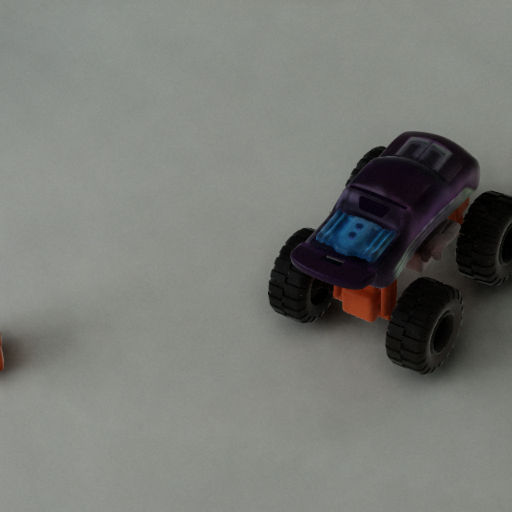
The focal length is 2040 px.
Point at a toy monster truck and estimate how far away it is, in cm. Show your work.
Location: (358, 262)
Edge pixels: (354, 315), (475, 158)
Apparent size = √((475 − 354)² + (315 − 158)²) = 198 px
True size ≈ 5.8 cm
Distance = focal length × true size / apparent size = 2040 × 5.8 / 198 = 59.8 cm
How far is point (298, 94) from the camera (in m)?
0.684
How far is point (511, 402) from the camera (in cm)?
58.4
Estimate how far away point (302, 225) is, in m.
0.640
